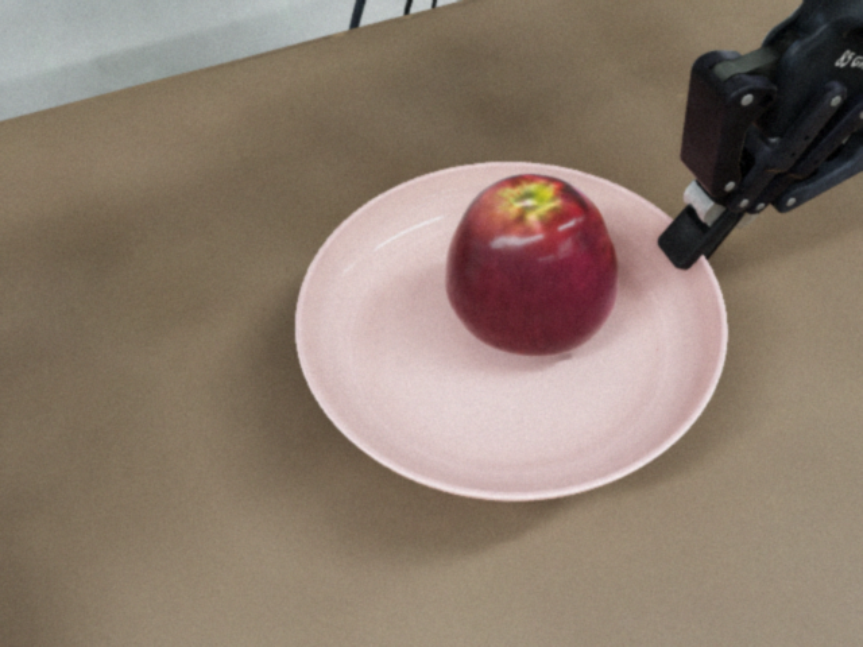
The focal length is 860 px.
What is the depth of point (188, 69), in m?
1.316
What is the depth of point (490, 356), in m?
0.411
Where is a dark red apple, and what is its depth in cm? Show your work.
Pixel: (522, 258)
Edges: (531, 174), (531, 357)
Size in the image = 357 − 174 = 183 px
Physical size ≈ 8.1 cm
Depth = focal length × physical size / size in the image = 860 × 8.1 / 183 = 38.1 cm
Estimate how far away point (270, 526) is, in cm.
40.4
